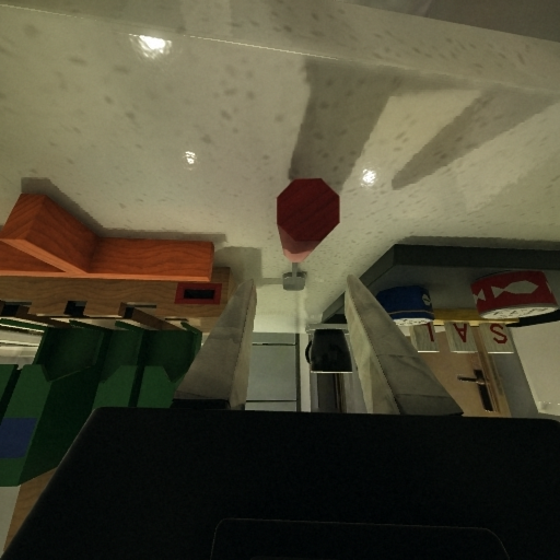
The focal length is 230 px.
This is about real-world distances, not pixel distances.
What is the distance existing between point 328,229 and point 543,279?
259 millimetres

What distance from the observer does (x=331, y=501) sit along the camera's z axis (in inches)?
1.55

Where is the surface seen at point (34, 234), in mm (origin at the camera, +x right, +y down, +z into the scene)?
(-132, -24, 123)

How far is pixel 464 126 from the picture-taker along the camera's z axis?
0.298 ft

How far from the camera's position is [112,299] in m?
0.199

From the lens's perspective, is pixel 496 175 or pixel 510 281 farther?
pixel 510 281

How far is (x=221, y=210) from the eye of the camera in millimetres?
141

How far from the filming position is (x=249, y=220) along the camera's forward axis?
5.93 inches

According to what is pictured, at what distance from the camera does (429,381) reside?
6.6 centimetres

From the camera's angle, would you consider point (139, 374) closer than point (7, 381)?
No

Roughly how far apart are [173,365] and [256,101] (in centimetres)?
26.9

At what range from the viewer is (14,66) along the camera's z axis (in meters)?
0.074

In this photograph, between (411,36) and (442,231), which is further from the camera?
(442,231)

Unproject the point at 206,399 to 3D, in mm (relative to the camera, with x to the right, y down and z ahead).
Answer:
(-20, 33, 63)

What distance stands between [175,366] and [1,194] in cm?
20.4

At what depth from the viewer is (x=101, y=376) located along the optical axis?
0.835ft

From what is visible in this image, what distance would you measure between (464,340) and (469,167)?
0.333m

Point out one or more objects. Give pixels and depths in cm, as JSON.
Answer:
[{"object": "tuna can", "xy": [528, 289], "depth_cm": 19.8}, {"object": "orange wooden bar", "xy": [38, 252], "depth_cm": 13.0}, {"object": "cup", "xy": [324, 341], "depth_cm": 47.9}, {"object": "letter", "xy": [458, 342], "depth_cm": 34.1}]
